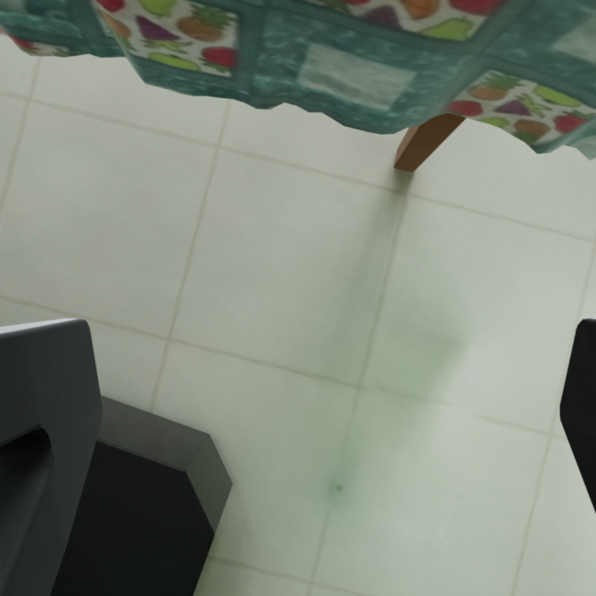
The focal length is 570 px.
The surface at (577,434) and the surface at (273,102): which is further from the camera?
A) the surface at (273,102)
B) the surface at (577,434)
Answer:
A)
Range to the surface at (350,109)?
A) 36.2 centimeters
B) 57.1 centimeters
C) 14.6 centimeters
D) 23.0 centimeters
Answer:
A)
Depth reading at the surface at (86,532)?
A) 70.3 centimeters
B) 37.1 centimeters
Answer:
A)
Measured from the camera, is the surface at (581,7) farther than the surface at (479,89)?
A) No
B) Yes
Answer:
A)
